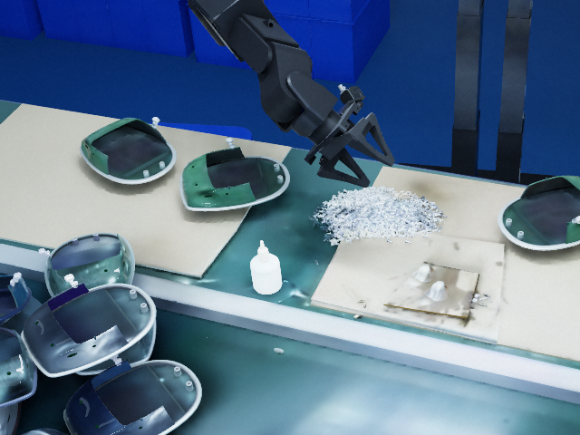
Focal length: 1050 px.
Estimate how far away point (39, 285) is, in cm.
172.1
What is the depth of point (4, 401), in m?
1.397
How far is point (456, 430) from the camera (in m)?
1.424
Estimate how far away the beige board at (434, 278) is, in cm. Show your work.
True size ~ 27.1 cm
Endpoints: (333, 255), (500, 294)
Apparent size = sqrt((500 - 333)**2 + (294 - 255)**2) = 171 px
Depth = focal length * true size / apparent size = 1050 * 27.1 / 171 = 166.4 cm
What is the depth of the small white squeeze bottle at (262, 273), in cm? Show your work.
True size ~ 4.5 cm
Endpoints: (252, 275), (280, 272)
Apparent size = sqrt((280 - 252)**2 + (275 - 272)**2) = 28 px
Depth = focal length * true size / apparent size = 1050 * 4.5 / 28 = 168.8 cm
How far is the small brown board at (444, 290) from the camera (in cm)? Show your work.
True size ~ 10.9 cm
Endpoints: (403, 283), (473, 296)
Apparent size = sqrt((473 - 403)**2 + (296 - 283)**2) = 71 px
Depth = focal length * true size / apparent size = 1050 * 10.9 / 71 = 161.2 cm
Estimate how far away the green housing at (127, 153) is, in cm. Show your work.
True size ~ 14.1 cm
Endpoints: (95, 170), (162, 136)
Apparent size = sqrt((162 - 95)**2 + (170 - 136)**2) = 75 px
Depth = focal length * true size / apparent size = 1050 * 14.1 / 75 = 197.4 cm
